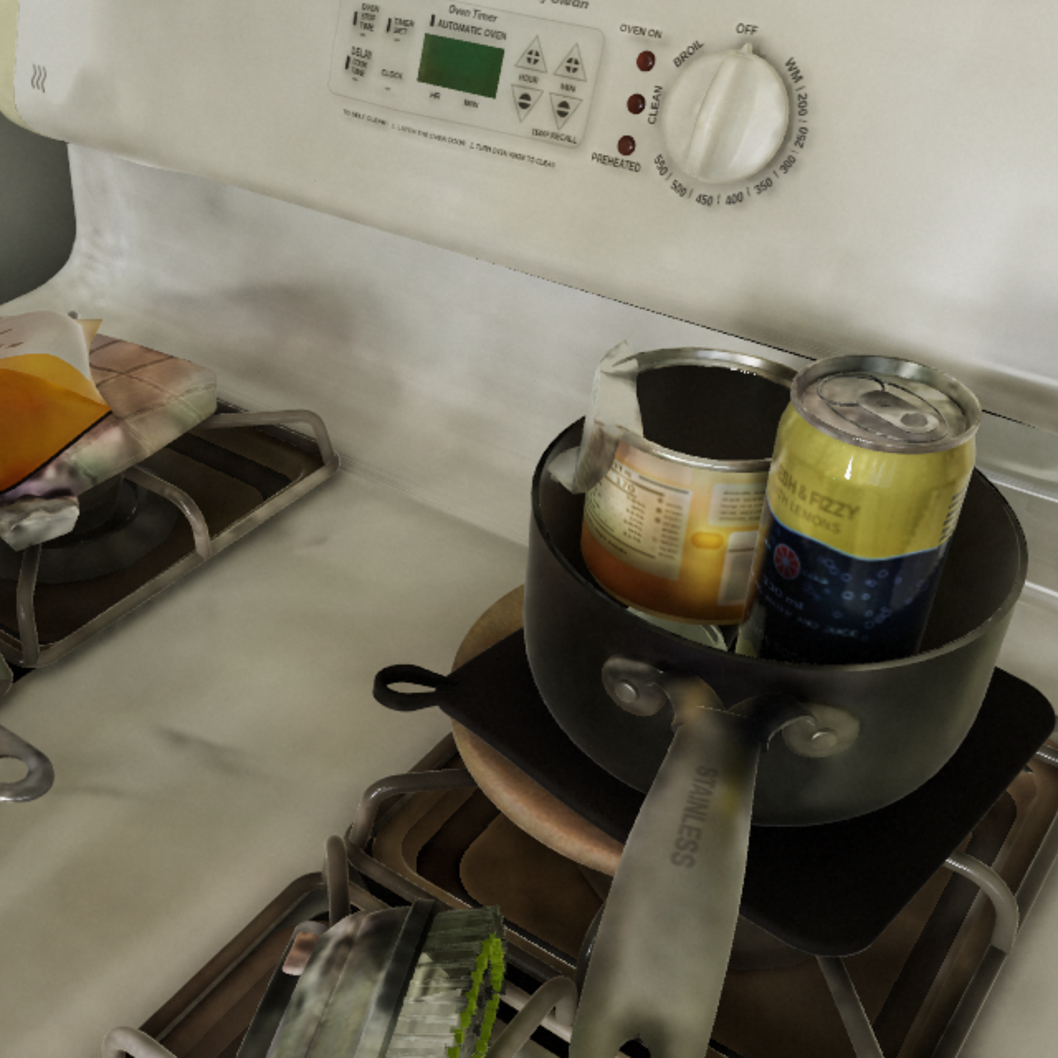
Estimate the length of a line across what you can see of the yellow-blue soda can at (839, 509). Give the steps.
Physical size ≈ 5.4 cm
Edge pixels: (765, 495), (953, 531)
Size in the image = √((953 - 765)² + (531 - 495)²) = 191 px
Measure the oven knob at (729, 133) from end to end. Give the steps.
Physical size ≈ 5.3 cm
Edge pixels: (709, 53), (741, 180)
Size in the image = √((741 - 709)² + (180 - 53)²) = 131 px
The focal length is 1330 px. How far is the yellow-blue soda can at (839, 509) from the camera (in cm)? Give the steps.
Distance from the camera = focal length · physical size / size in the image = 1330 · 5.4 / 191 = 37.6 cm
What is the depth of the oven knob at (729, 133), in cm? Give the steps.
Distance from the camera = focal length · physical size / size in the image = 1330 · 5.3 / 131 = 53.8 cm
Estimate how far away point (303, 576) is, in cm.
65.4
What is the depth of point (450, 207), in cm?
64.3
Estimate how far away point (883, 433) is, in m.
0.38
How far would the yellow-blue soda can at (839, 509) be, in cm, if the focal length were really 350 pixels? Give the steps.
Distance from the camera = focal length · physical size / size in the image = 350 · 5.4 / 191 = 9.9 cm
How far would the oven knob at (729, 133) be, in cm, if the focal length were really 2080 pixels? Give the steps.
Distance from the camera = focal length · physical size / size in the image = 2080 · 5.3 / 131 = 84.2 cm
